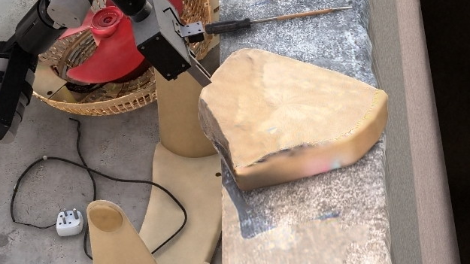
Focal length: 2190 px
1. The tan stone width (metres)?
0.3 metres wide.
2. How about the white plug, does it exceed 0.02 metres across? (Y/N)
Y.
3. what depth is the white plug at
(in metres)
Roughly 3.9 metres from the viewpoint.
